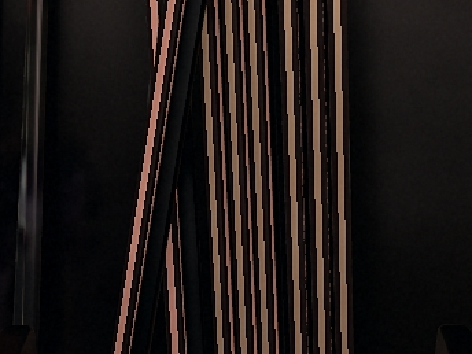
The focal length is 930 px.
- What's the along-axis gap between the gripper tips and the spot at pixel (x=360, y=73) (cm)? Just the number.
= 5.1
- What is the current distance between the fingertips and the spot at pixel (x=362, y=191) (cm)? Just the number.
= 5.1
- Please say if the spot at pixel (x=360, y=73) is on the left or right of the tool.
= right
- To center the gripper's aim on the spot at pixel (x=360, y=73), which vertical direction in the camera picture?
= up
